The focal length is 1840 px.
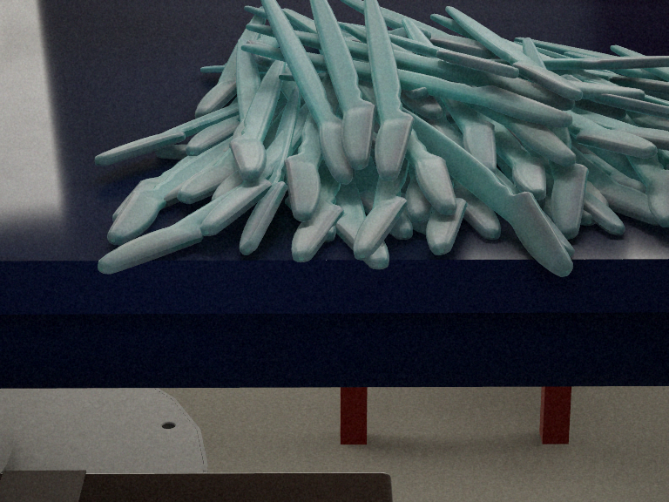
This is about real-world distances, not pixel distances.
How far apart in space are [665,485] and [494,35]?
1.312 metres

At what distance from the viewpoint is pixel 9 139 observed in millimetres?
756

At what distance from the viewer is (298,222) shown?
0.666 metres

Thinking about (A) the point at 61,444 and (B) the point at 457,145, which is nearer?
(B) the point at 457,145

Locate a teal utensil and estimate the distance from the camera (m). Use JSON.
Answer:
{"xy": [526, 213], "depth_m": 0.640}

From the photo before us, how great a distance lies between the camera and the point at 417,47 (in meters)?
0.751

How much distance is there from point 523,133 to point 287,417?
4.894 ft

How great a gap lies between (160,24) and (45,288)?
31.9cm

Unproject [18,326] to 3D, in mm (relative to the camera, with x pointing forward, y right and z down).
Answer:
(644, -111, 26)

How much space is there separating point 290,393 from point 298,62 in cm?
150.4

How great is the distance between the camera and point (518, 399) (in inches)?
86.62

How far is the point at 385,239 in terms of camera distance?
651 mm

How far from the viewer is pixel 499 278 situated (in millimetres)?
635

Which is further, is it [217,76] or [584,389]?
[584,389]

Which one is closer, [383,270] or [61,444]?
[383,270]

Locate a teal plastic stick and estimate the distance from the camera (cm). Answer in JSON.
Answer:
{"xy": [309, 153], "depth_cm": 68.5}

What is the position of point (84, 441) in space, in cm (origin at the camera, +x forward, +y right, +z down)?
(152.1, -20.7, 15.7)

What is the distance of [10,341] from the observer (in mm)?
646

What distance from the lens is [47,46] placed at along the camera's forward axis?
889mm
